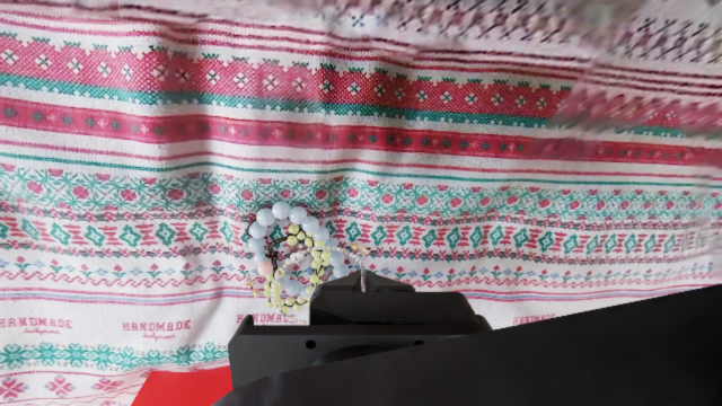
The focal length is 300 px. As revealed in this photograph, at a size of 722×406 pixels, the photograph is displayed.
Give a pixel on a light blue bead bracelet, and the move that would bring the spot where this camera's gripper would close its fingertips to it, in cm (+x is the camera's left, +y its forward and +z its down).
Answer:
(341,271), offset (1.5, -0.3, -0.6)

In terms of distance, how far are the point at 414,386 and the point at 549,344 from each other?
0.035 feet

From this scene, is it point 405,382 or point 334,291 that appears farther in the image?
point 334,291

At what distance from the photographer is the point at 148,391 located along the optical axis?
0.21 metres

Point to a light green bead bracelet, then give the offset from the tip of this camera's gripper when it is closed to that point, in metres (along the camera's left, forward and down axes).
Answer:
(265, 271), offset (0.063, -0.022, -0.010)

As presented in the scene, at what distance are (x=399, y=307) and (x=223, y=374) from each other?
174 mm

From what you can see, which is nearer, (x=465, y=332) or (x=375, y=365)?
(x=375, y=365)

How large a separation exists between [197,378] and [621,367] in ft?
0.89

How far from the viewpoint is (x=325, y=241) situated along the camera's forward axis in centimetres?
20.8

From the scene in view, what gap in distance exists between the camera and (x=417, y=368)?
2.5cm

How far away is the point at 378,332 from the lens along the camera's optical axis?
0.369ft

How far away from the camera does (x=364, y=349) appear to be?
11.0 cm

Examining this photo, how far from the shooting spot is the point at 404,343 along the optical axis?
0.11 metres

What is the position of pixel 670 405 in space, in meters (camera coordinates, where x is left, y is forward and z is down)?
(-0.019, 0.018, 0.012)

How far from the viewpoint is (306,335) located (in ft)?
0.36

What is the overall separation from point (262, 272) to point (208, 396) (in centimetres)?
9.9

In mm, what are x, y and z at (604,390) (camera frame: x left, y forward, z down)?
(-16, 19, 12)

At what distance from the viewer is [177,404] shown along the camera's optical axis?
0.20 metres

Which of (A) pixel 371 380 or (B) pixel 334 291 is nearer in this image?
(A) pixel 371 380
